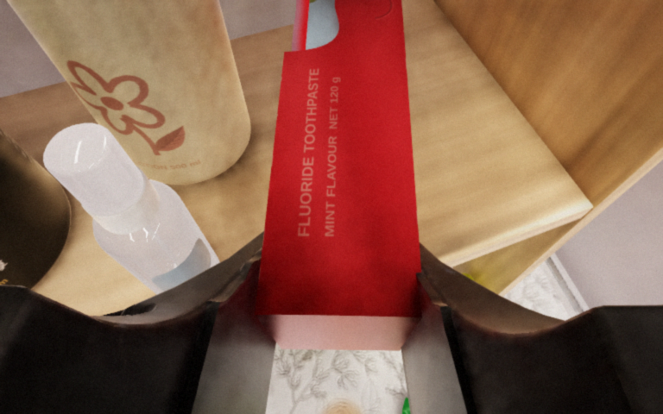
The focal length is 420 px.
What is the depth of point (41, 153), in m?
0.246
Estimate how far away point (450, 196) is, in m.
0.231
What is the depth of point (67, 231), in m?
0.217
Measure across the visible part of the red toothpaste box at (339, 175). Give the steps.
True size ~ 3.9 cm
Opposite edges: (270, 175), (414, 175)
Size in the image = 414 - 270 = 144 px
